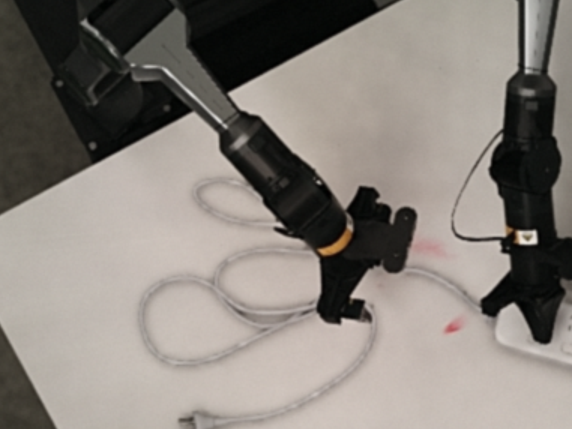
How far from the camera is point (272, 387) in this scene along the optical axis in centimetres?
242.6

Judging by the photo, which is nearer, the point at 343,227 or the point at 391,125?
the point at 343,227

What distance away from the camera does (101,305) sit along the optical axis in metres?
2.46

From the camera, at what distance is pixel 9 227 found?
8.195 feet

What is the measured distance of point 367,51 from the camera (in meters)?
2.56

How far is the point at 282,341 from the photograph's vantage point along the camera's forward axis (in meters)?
2.44

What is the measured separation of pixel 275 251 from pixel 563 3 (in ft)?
1.63

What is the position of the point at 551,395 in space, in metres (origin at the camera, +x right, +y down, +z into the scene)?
(0.321, 0.218, 2.413)

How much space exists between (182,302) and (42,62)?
102.3cm

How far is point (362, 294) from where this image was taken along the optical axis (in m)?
2.46

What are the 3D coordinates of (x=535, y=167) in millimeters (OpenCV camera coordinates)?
(280, -53, 2247)

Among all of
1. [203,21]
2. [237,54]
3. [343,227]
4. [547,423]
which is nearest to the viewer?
[343,227]

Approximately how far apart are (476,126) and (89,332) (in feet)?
1.80

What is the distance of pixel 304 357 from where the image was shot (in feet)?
7.99

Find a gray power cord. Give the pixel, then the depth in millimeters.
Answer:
[295, 311], 2441 millimeters

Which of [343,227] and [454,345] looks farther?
[454,345]

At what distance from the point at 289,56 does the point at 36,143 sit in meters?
0.47

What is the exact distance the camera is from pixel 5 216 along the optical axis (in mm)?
2502
